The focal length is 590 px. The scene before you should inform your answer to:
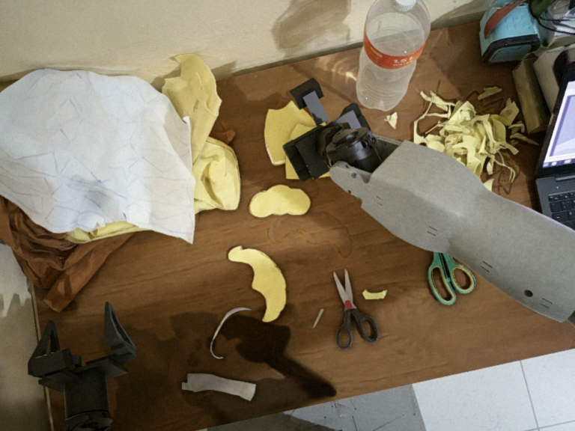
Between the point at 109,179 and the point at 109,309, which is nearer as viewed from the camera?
the point at 109,309

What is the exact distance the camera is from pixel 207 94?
962mm

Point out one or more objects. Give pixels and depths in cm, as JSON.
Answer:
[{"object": "yellow fabric", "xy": [193, 84], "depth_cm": 98.4}, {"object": "clear water bottle", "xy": [391, 58], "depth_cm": 79.6}, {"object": "small blue pouch", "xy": [515, 27], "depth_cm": 94.7}, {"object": "white sheet", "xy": [58, 171], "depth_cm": 85.8}, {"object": "black handled scissors", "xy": [349, 296], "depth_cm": 99.2}]

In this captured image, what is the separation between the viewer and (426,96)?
1029 millimetres

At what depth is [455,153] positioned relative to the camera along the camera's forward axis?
1007mm

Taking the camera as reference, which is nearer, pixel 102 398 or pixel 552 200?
pixel 102 398

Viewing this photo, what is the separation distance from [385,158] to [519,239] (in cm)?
21.7

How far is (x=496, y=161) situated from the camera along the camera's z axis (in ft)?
3.268

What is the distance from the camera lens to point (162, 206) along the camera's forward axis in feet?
3.186

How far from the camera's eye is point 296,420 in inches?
54.99

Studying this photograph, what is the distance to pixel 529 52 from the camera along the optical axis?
0.974 meters

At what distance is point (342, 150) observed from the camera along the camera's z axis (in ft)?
2.469

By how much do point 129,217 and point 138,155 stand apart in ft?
0.352

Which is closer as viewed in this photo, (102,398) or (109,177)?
(102,398)

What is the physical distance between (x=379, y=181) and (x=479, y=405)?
3.699 feet

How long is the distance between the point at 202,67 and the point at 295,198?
0.268 meters

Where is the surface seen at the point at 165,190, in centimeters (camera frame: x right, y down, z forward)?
(-20.2, -4.1, 97.1)

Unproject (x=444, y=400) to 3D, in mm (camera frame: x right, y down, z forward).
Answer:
(430, 508, 1617)
